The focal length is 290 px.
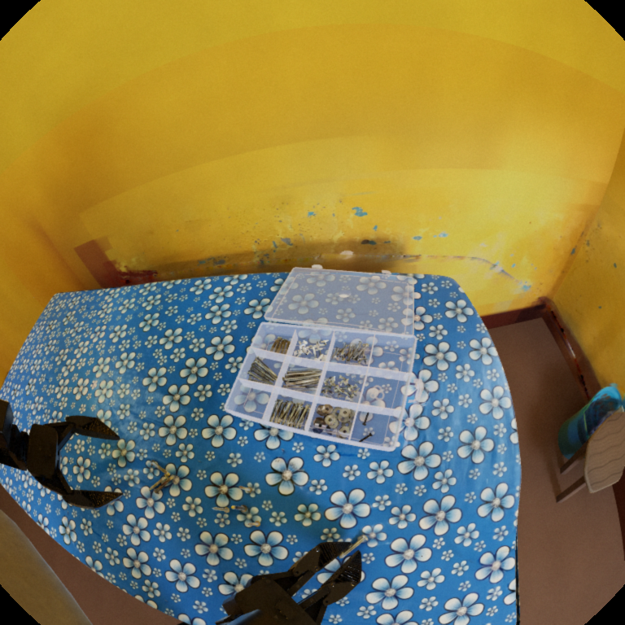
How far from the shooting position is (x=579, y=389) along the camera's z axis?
0.94 m

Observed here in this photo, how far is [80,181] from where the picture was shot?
1.859 ft

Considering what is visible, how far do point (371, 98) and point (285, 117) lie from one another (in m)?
0.21

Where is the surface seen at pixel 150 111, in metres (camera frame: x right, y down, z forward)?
(-0.384, -0.477, 0.480)

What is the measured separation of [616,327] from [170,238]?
68.14 inches

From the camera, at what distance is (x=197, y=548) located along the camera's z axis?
298 millimetres

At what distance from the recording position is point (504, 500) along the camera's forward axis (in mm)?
284

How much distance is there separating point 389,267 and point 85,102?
1.04m

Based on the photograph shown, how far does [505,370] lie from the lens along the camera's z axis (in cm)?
111.9

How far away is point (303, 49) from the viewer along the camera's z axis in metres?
0.42

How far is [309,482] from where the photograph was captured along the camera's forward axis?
14.13 inches

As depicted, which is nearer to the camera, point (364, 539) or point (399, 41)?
point (364, 539)

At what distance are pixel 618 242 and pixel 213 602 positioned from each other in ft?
5.20

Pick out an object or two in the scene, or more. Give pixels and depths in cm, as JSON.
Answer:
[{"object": "clear organizer box", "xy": [352, 301], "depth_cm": 54.9}]

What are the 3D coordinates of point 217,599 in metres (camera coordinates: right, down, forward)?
(-0.135, 0.410, 0.243)

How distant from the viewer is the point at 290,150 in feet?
2.02

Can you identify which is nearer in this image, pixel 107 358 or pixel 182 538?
pixel 182 538

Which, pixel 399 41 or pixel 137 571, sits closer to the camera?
pixel 137 571
